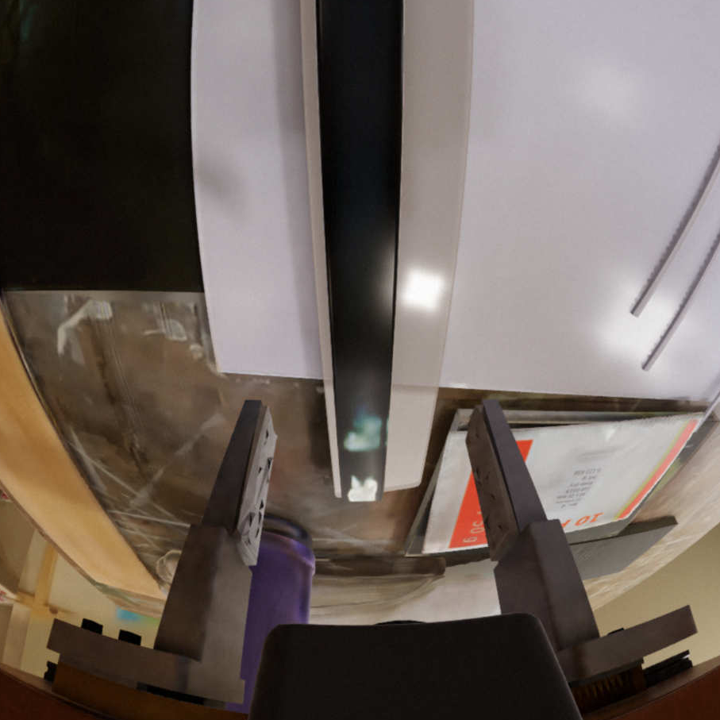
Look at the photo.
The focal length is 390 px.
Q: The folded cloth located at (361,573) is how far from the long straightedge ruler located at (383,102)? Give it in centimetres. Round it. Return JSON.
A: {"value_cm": 35}
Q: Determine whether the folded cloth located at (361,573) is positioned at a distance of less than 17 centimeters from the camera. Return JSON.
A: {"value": false}
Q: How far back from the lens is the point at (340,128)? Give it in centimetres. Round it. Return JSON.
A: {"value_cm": 11}
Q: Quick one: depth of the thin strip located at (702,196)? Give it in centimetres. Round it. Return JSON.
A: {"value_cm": 12}
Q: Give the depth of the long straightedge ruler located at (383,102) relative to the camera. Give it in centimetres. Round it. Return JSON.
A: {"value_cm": 10}
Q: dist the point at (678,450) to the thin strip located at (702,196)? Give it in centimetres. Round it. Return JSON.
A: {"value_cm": 19}
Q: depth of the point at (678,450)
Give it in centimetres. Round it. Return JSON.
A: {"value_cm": 22}
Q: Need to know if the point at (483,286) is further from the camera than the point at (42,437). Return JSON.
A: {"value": false}
